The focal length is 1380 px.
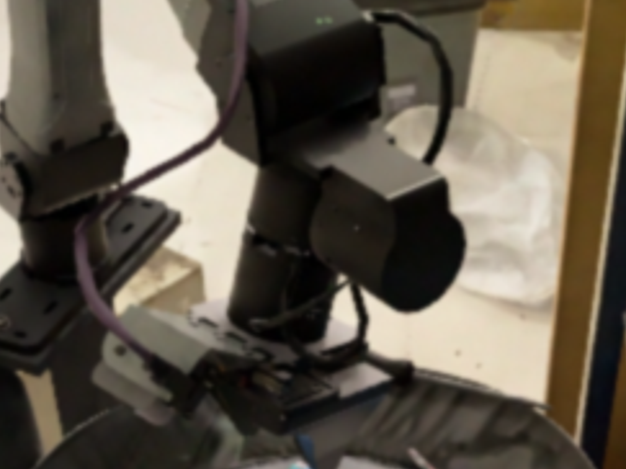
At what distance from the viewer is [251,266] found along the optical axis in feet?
2.474

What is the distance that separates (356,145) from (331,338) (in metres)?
0.127

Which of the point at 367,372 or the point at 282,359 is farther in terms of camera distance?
the point at 367,372

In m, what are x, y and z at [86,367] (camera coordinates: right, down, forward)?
(-0.182, 0.108, 1.138)

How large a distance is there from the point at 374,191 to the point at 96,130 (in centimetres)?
37.5

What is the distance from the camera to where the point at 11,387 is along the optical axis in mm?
1031

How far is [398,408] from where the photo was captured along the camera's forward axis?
0.944 metres

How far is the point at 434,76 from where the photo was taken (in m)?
1.820

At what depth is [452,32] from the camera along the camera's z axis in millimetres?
1789

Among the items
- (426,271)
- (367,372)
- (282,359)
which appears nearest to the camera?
(426,271)

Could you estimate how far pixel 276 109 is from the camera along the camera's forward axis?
686 millimetres

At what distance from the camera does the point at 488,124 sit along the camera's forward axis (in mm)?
1835

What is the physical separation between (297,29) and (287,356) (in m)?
0.175

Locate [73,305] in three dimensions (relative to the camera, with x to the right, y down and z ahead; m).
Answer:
(-0.178, 0.054, 1.061)

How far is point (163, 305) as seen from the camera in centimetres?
151.9

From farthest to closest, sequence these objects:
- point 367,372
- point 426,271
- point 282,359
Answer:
point 367,372, point 282,359, point 426,271

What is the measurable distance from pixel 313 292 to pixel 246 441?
205mm

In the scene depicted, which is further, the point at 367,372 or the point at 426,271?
the point at 367,372

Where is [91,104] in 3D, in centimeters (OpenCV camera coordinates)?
(-15.0, -8.8, 97.6)

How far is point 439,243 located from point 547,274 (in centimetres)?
99.3

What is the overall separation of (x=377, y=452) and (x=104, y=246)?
0.302m

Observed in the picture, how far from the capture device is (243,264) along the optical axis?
760mm
